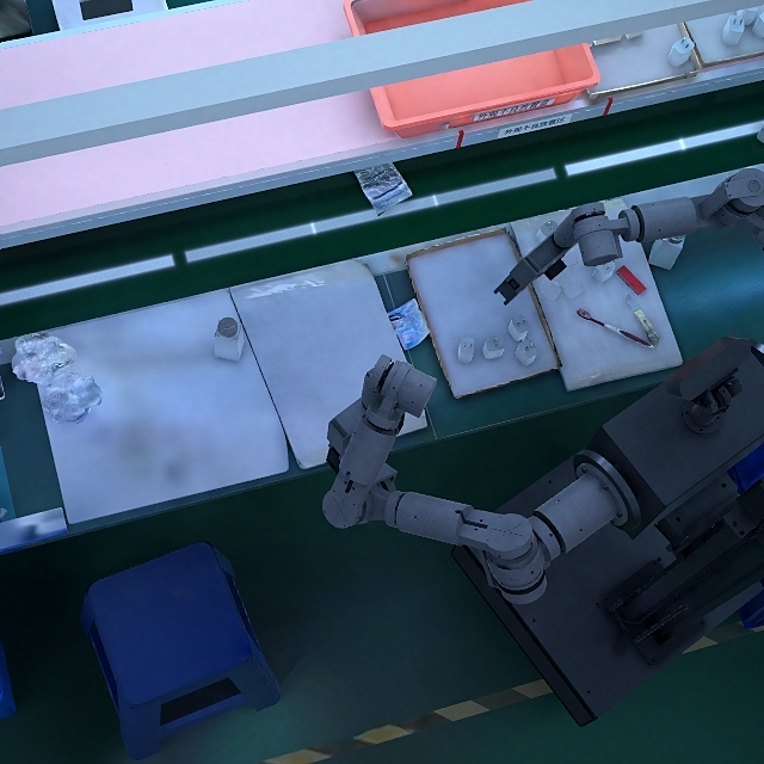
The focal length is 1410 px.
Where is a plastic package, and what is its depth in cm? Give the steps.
Position in the image: (393, 188)
Edge pixels: (365, 194), (399, 173)
Apparent size = sqrt((399 - 365)^2 + (194 - 173)^2) = 40 px
Real size ≈ 9.5 cm
Depth = focal length * real size / apparent size = 1410 * 9.5 / 40 = 334.9 cm
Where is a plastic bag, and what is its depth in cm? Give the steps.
Position in the image: (401, 320)
Edge pixels: (400, 306), (418, 343)
Apparent size = sqrt((418 - 400)^2 + (343 - 306)^2) = 41 px
Real size ≈ 9.4 cm
Depth = focal length * real size / apparent size = 1410 * 9.4 / 41 = 323.3 cm
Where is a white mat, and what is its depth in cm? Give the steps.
Position in the image: (578, 349)
Edge pixels: (550, 329), (658, 295)
Apparent size = sqrt((658 - 550)^2 + (329 - 295)^2) = 113 px
Real size ≈ 26.5 cm
Depth = focal length * real size / apparent size = 1410 * 26.5 / 113 = 330.7 cm
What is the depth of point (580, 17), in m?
2.04
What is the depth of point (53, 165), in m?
2.66
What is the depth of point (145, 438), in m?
2.97
